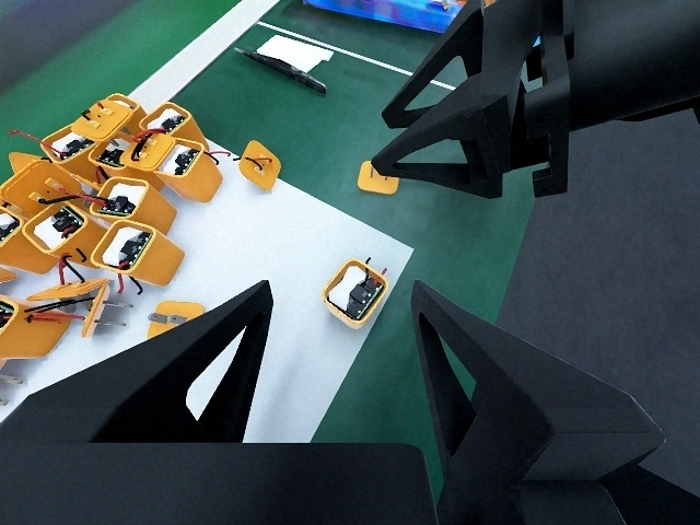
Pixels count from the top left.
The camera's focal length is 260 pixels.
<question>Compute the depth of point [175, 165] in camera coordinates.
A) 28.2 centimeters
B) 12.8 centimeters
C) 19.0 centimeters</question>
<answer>C) 19.0 centimeters</answer>
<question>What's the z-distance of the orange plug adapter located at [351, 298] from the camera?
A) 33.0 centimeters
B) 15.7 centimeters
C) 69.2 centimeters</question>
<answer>B) 15.7 centimeters</answer>
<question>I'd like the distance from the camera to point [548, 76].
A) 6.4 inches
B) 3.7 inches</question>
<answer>B) 3.7 inches</answer>
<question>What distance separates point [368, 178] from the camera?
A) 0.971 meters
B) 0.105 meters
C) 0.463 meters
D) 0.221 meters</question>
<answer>D) 0.221 meters</answer>
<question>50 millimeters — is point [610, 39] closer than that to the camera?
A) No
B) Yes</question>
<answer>A) No</answer>
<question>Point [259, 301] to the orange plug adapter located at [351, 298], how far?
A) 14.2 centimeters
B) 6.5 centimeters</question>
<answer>B) 6.5 centimeters</answer>
